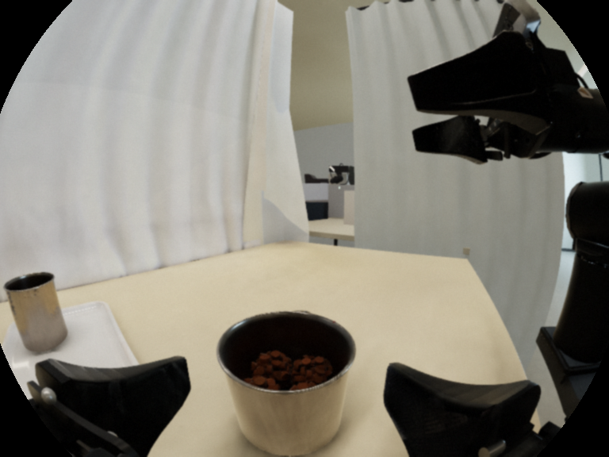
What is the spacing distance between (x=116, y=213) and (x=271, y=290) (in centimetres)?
39.8

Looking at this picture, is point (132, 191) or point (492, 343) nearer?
point (492, 343)

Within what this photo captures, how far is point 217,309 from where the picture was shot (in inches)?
12.16

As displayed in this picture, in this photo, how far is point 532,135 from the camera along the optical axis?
0.082 metres

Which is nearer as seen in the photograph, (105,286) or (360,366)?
(360,366)

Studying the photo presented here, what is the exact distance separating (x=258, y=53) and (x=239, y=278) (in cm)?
83.7

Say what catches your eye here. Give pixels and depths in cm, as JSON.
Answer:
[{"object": "steel mug", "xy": [271, 422], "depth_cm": 8.7}]

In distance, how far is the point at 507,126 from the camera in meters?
0.105

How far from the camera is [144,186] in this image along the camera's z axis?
443 mm

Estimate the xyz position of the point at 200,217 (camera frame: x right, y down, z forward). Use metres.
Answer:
(-0.298, -0.031, 0.593)

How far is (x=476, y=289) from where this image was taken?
1.144 ft

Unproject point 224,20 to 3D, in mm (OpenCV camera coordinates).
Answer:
(-283, -739, 515)

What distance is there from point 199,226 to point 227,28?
0.706 metres

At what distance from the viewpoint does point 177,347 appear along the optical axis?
0.203m

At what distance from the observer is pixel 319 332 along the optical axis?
0.508 ft

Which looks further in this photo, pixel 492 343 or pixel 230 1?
pixel 230 1

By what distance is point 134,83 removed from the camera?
35.4 cm

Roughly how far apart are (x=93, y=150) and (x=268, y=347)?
1.734 ft
